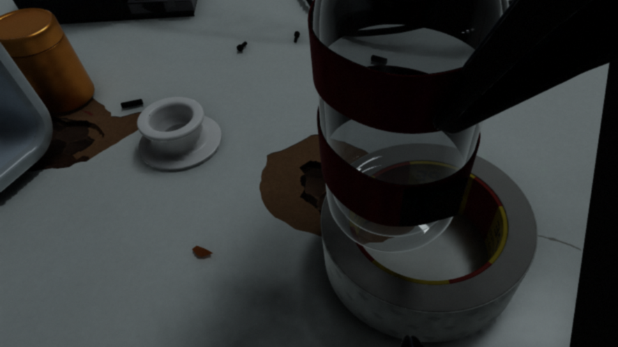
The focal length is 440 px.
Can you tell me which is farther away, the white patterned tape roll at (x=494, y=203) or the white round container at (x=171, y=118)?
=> the white round container
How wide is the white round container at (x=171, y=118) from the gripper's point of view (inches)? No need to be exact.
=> approx. 2in
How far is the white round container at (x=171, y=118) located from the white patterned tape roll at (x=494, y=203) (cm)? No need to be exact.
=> approx. 23cm
